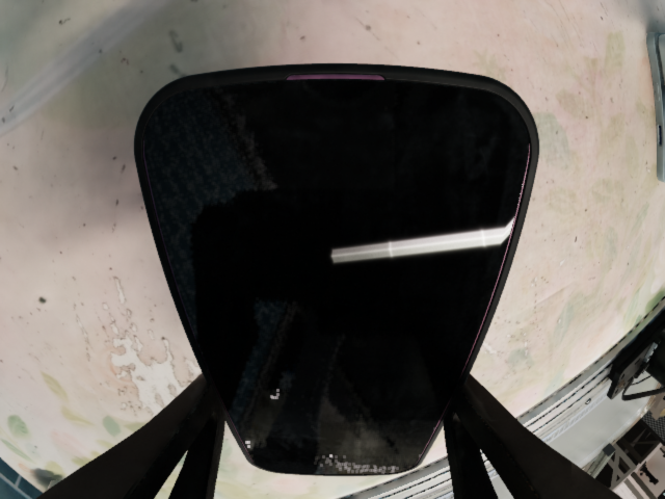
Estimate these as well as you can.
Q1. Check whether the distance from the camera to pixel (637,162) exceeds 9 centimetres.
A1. Yes

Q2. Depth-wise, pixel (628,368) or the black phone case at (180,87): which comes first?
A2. The black phone case at (180,87)

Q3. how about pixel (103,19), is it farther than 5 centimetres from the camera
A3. Yes

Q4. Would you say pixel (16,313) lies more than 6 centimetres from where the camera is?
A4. Yes

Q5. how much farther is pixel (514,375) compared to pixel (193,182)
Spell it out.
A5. Nineteen centimetres

